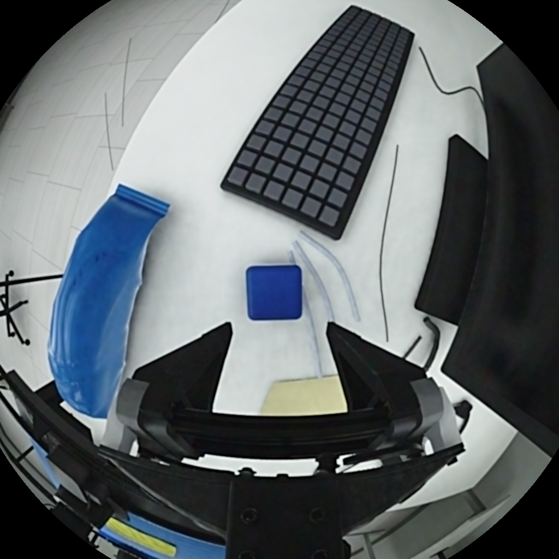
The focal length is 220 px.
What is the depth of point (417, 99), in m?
0.197
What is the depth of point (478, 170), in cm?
18.5
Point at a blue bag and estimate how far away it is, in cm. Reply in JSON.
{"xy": [92, 284], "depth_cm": 13.6}
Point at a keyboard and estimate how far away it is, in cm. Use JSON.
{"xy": [292, 140], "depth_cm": 18.2}
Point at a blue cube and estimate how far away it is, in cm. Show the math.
Pixel: (273, 299)
Opposite edges: (246, 292), (302, 292)
Apparent size = 302 − 246 = 56 px
True size ≈ 4.5 cm
Depth = focal length × true size / apparent size = 220 × 4.5 / 56 = 17.7 cm
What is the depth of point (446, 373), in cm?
16.3
